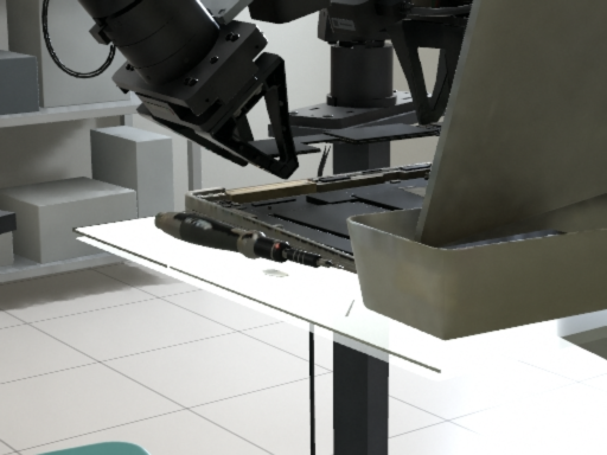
What's the z-distance of the point at x=415, y=200 from the camera, in metres?
=> 0.916 meters
For this image, determine the depth of the point at x=353, y=372. (Unit: metres)
=> 1.422 meters
Is the point at x=577, y=196 nearer to the point the photo was taken from than the point at x=257, y=453? Answer yes or no.
=> yes
Work out how far the point at x=202, y=231 is from the camera's viewpoint. (Unit: metres)
=> 0.827 meters
Where along the depth axis is the point at x=372, y=109, counting from the camera, in metres?
=> 1.338 meters
How far do you reckon the point at x=353, y=372 is from the point at x=202, y=231, in metres?
=> 0.623 meters
